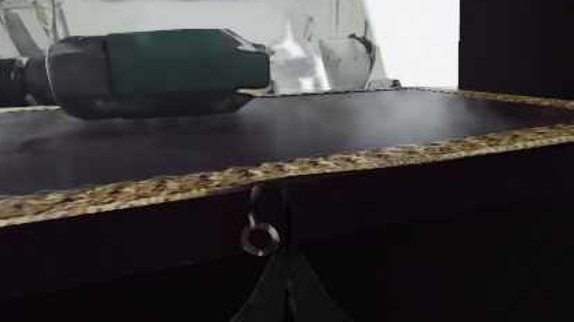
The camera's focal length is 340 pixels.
Query: What's the distance between the gripper's fingertips and the power drill seen at (139, 72), in centimetres? Round it. Return JSON.
Result: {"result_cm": 20}
